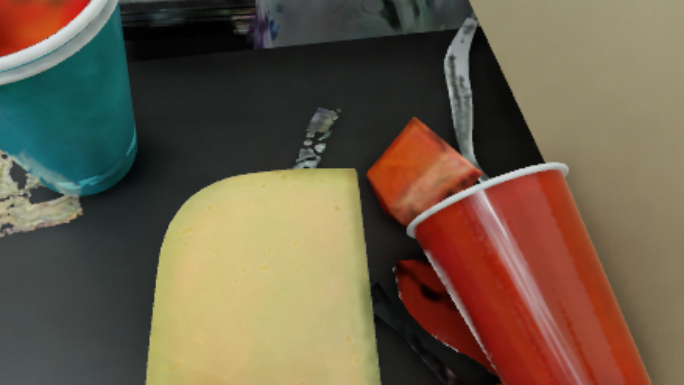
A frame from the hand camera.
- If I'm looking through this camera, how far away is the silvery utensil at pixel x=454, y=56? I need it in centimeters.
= 32.4
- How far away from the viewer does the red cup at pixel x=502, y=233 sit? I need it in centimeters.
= 20.0
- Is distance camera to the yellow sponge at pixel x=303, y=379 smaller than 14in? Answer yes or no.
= yes
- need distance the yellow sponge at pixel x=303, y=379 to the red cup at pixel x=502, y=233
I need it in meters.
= 0.104
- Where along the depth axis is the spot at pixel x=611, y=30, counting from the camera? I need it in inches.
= 10.1
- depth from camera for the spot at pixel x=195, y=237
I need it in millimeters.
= 158
